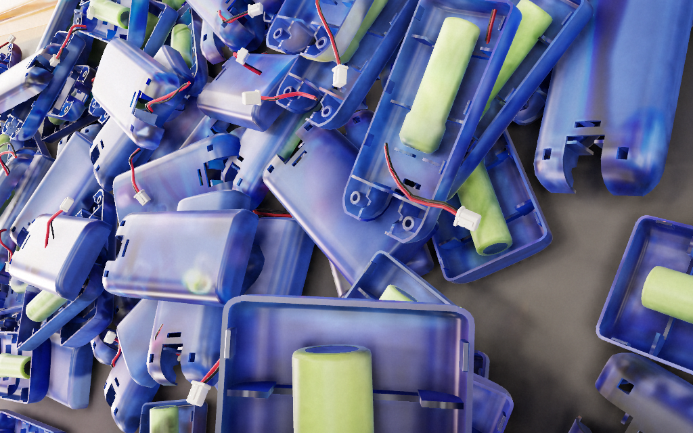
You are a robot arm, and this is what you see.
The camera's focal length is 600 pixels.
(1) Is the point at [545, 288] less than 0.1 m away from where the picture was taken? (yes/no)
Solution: no
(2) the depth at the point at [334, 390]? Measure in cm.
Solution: about 9.7 cm
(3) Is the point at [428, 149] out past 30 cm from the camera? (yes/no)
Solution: no
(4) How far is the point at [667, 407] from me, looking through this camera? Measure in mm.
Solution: about 168 mm
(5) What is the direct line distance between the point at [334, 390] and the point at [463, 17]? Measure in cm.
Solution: about 17.5 cm
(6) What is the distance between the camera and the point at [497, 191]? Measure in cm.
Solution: about 24.0 cm
